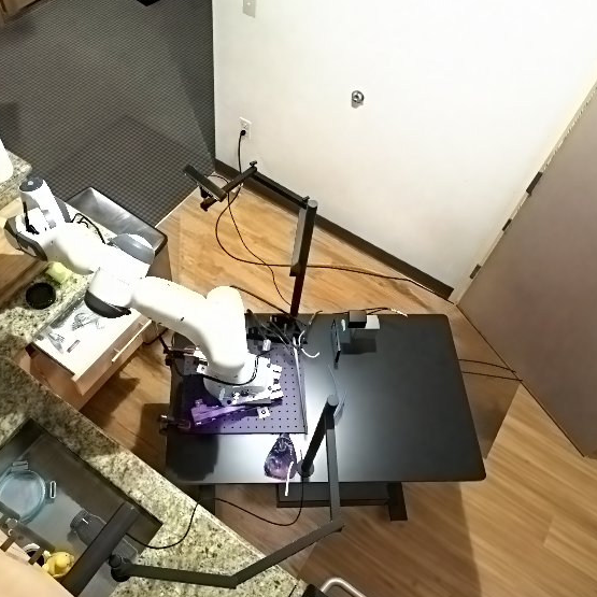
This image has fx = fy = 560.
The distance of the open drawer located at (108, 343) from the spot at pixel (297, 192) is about 5.3 ft.
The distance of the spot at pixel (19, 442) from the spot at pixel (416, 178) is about 6.3 ft.
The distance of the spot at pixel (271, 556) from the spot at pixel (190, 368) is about 2.8 ft.
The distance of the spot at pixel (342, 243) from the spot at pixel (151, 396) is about 4.4 ft.
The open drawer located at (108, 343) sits 6.0 ft from the camera.
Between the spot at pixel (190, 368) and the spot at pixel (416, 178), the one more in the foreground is the spot at pixel (190, 368).
